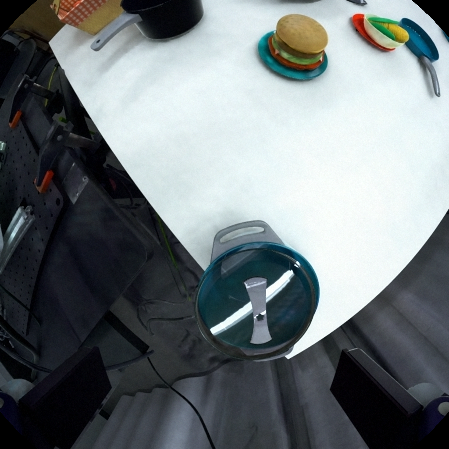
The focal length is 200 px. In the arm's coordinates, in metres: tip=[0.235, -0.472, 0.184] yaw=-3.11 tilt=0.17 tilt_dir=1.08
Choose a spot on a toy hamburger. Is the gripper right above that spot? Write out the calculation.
Toy hamburger: at (294, 36)
Going straight down, the gripper lands at: (233, 274)
Offset right in the picture ≈ 0.070 m
Offset up in the picture ≈ 0.254 m
Picture right, in the arm's axes = (cos(yaw), sin(yaw)) = (cos(-3.11), sin(-3.11)) = (-1.000, -0.032)
Picture up, in the arm's axes = (-sin(yaw), cos(yaw)) = (0.032, -1.000)
Move = offset right × picture right + offset up × picture up = 0.070 × (-1.000, -0.032) + 0.254 × (0.032, -1.000) = (-0.062, -0.256) m
Target = tip + move = (0.235, -0.472) + (-0.062, -0.256) = (0.173, -0.728) m
Distance to move = √((-0.062)² + (-0.256)²) = 0.263 m
Lined up (within 0.02 m)? 0.263 ≥ 0.02, so no
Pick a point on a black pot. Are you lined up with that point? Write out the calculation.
Black pot: at (154, 13)
Going straight down, the gripper lands at: (233, 274)
Offset right in the picture ≈ -0.101 m
Offset up in the picture ≈ 0.315 m
Picture right, in the arm's axes = (cos(yaw), sin(yaw)) = (cos(-3.11), sin(-3.11)) = (-1.000, -0.032)
Picture up, in the arm's axes = (-sin(yaw), cos(yaw)) = (0.032, -1.000)
Move = offset right × picture right + offset up × picture up = -0.101 × (-1.000, -0.032) + 0.315 × (0.032, -1.000) = (0.111, -0.312) m
Target = tip + move = (0.235, -0.472) + (0.111, -0.312) = (0.346, -0.784) m
Distance to move = √(0.111² + (-0.312)²) = 0.331 m
Lined up (within 0.02 m)? 0.331 ≥ 0.02, so no
